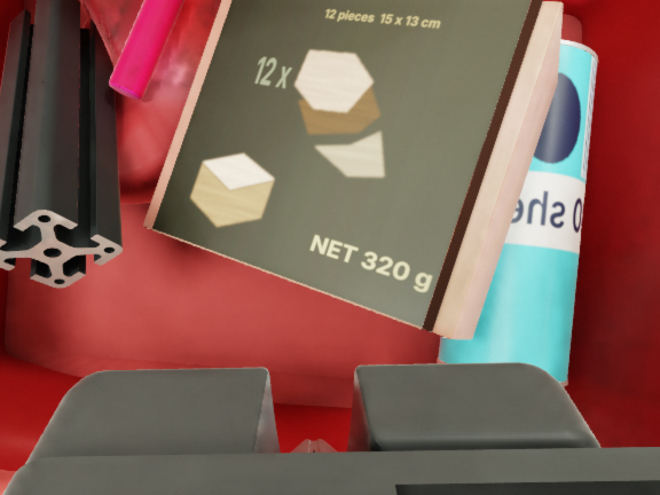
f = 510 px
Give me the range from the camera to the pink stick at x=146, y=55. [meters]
Maybe 0.239 m.
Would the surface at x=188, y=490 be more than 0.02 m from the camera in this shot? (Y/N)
Y
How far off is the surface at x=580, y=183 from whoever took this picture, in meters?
Depth: 0.252 m.
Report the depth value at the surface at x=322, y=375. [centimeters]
29.7 cm, roughly.
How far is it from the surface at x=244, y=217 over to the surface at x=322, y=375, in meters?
About 0.122 m, straight-line.
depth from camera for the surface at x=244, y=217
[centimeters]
Looks like 21.8 cm.
